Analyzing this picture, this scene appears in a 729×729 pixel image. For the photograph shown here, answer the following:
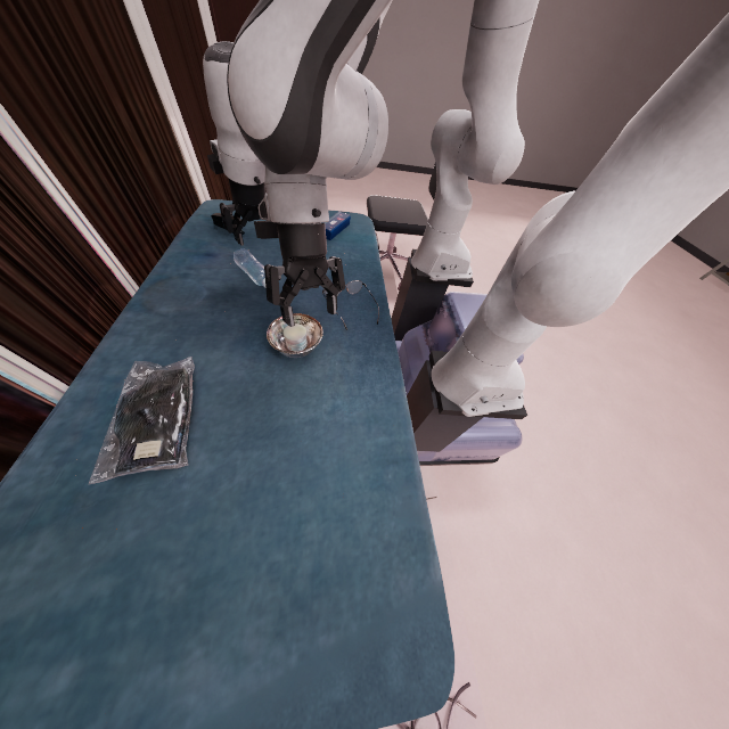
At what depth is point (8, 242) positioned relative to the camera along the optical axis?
478 millimetres

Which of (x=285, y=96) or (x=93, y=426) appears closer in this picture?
(x=285, y=96)

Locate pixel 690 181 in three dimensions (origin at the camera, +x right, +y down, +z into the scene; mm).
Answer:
(283, -159, 212)

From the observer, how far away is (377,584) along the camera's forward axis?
37.7 cm

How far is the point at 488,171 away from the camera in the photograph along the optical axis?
582 millimetres

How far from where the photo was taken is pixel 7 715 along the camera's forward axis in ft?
0.902

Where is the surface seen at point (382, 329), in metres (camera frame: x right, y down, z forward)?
(0.050, -0.099, 0.696)

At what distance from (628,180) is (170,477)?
0.721 metres

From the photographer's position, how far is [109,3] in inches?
26.01

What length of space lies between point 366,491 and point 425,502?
0.112 metres

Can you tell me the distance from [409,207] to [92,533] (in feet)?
7.369

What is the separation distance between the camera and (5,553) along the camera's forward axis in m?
0.349

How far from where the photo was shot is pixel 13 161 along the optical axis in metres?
0.533

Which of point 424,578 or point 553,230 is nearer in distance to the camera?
point 553,230

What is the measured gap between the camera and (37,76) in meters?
0.560

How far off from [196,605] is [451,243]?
98.6 centimetres

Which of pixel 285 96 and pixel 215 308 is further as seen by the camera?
pixel 215 308

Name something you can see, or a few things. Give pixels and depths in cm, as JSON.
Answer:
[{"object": "clear plastic bag", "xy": [142, 431], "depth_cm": 43.6}, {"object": "clear plastic bottle", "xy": [253, 271], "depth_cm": 70.5}, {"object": "office chair", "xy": [403, 215], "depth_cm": 179.5}]
